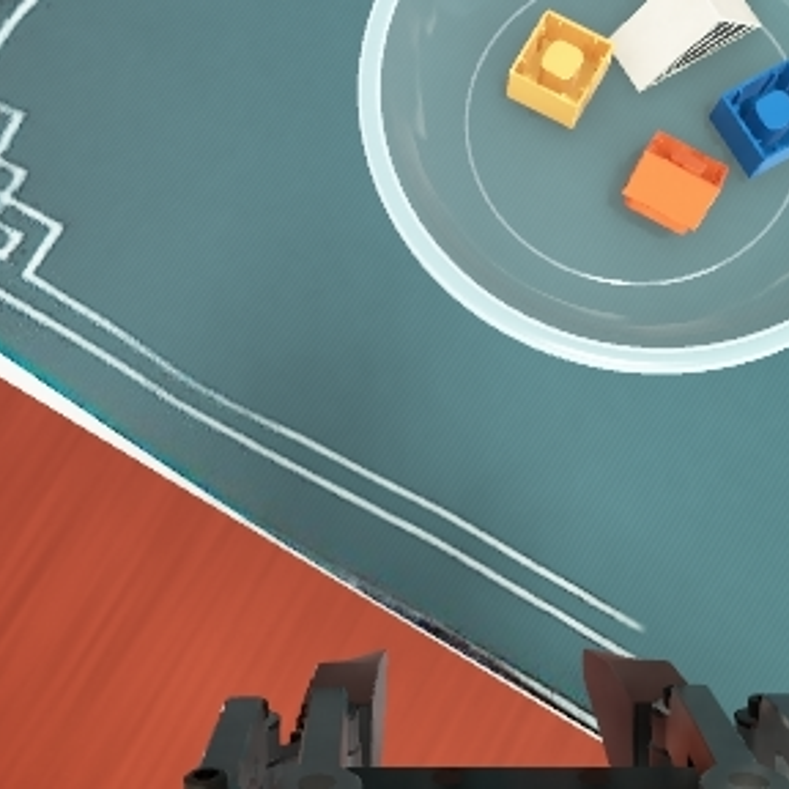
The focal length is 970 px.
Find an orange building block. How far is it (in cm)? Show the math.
Location: (686, 187)
Edges: (637, 164), (711, 205)
Size in the image = √((711 − 637)² + (205 − 164)²) = 85 px
True size ≈ 3.2 cm
Distance from the camera = focal length × true size / size in the image = 970 × 3.2 / 85 = 36.5 cm
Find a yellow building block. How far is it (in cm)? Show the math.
Location: (554, 67)
Edges: (523, 50), (597, 87)
Size in the image = √((597 − 523)² + (87 − 50)²) = 83 px
True size ≈ 3.4 cm
Distance from the camera = focal length × true size / size in the image = 970 × 3.4 / 83 = 39.7 cm
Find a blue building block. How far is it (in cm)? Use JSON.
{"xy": [757, 141], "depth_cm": 38.2}
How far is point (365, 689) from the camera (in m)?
0.177
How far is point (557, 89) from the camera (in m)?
0.400
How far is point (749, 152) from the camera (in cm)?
38.8
